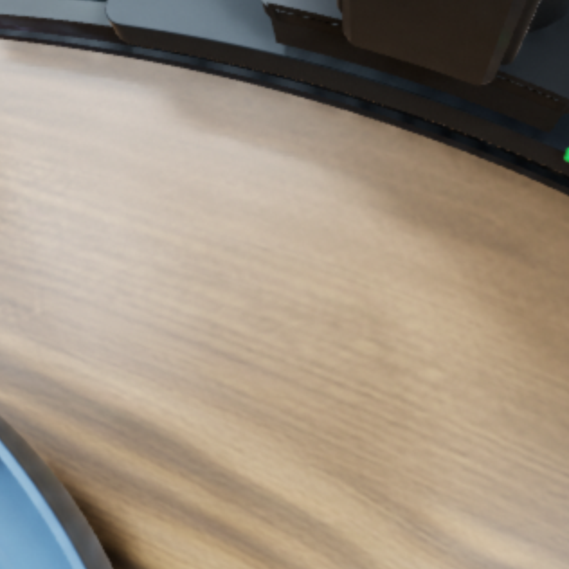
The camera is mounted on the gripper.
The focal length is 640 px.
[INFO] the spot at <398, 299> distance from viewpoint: 148 millimeters
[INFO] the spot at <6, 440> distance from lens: 105 millimeters
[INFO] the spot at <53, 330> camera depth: 154 millimeters
